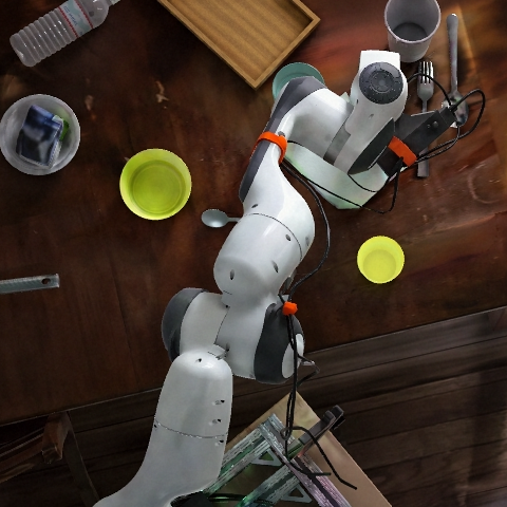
<question>Estimate the camera's range to the yellow bowl at [148, 179]. Round it. Write numbers in words.</question>
<answer>Fourteen feet</answer>
<question>Along the viewing direction, how far away is the clear water bottle at [70, 17]? Round it. Write numbers in words.</question>
<answer>Fourteen feet</answer>
<question>Give me the range from the camera to the spoon at [452, 36]. Round it. Write numbers in words.</question>
<answer>Fourteen feet</answer>
